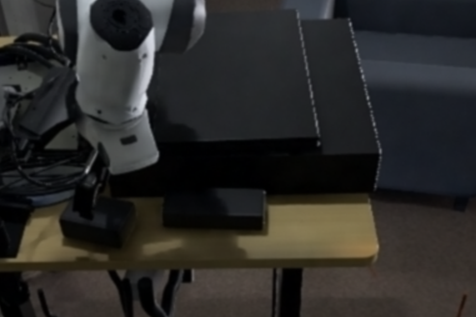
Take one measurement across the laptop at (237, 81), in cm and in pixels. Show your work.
Real size ≈ 25.6 cm
Opposite edges: (157, 84), (308, 79)
Apparent size = √((308 - 157)² + (84 - 79)²) = 151 px
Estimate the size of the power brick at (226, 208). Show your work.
Real size ≈ 15.9 cm
Opposite edges: (162, 207), (264, 210)
Apparent size = √((264 - 162)² + (210 - 207)²) = 102 px
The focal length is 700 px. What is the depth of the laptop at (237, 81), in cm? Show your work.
Distance from the camera = focal length × real size / apparent size = 700 × 25.6 / 151 = 118.7 cm
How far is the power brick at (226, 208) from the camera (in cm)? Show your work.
Distance from the camera = focal length × real size / apparent size = 700 × 15.9 / 102 = 109.1 cm
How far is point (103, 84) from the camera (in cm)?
79.6
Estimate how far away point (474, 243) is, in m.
2.539
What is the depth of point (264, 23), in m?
1.320
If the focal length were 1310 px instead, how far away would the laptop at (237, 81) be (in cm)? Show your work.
Distance from the camera = focal length × real size / apparent size = 1310 × 25.6 / 151 = 222.1 cm
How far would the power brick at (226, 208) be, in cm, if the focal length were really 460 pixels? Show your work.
Distance from the camera = focal length × real size / apparent size = 460 × 15.9 / 102 = 71.7 cm
